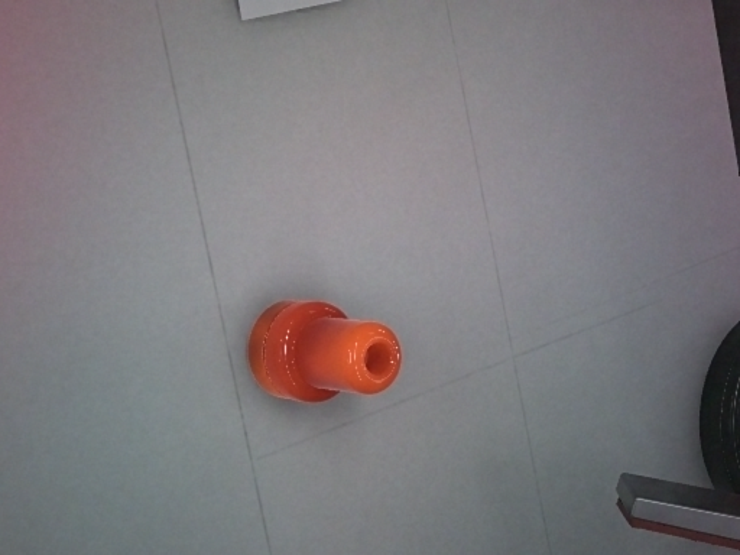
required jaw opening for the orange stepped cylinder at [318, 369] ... 0.023 m
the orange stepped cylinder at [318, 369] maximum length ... 0.035 m
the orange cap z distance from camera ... 0.463 m
